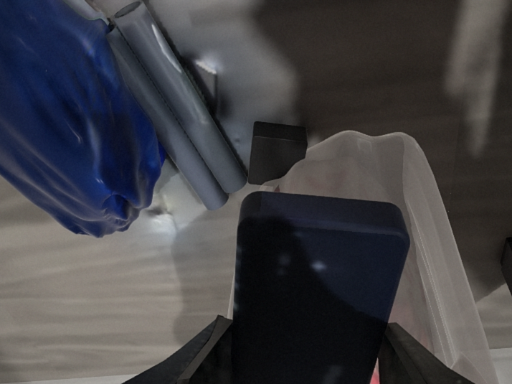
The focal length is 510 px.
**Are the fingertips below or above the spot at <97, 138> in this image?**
Below.

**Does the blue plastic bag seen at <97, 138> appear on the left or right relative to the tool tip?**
Left.

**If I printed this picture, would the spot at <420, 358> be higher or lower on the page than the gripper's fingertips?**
Lower.

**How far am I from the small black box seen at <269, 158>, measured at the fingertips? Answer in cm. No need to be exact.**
About 29 centimeters.

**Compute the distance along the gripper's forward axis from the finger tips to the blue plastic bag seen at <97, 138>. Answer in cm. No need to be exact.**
About 17 centimeters.

